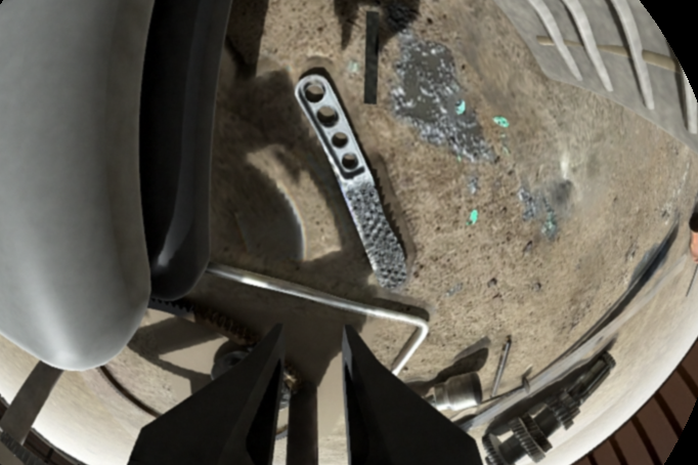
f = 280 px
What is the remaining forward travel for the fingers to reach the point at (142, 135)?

0.038 metres

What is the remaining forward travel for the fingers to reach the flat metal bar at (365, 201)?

0.149 metres

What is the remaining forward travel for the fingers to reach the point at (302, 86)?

0.147 metres

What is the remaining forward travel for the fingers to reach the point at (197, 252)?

0.062 metres

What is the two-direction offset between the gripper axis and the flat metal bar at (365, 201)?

Right: 0.041 metres, up: 0.012 metres

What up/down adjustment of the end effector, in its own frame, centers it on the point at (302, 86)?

Up: 0.110 metres

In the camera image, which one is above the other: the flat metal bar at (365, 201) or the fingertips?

The flat metal bar at (365, 201)

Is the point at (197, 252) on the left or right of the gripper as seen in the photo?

Left

